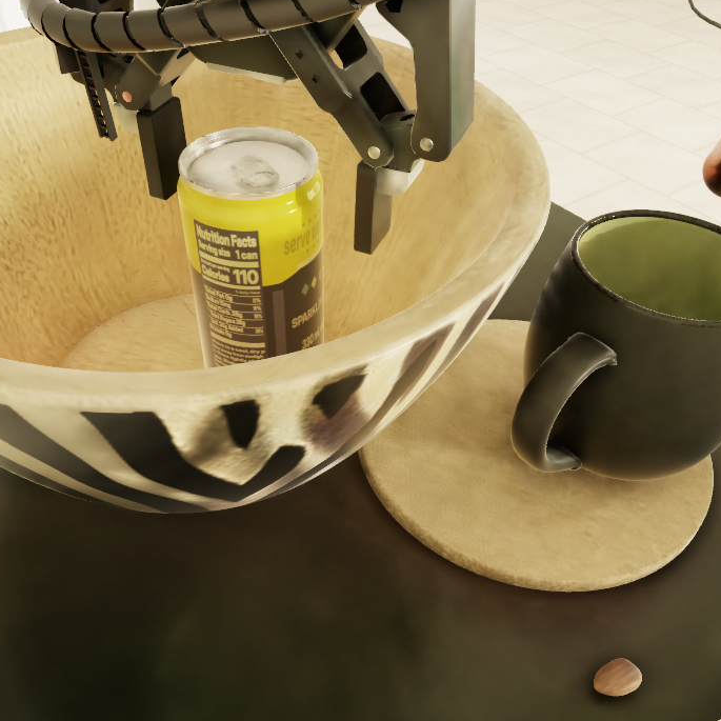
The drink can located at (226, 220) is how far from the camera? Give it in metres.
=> 0.280
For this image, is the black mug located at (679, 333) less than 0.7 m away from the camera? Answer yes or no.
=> Yes
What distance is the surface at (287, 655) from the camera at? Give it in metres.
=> 0.312
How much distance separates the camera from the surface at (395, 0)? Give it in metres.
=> 0.226
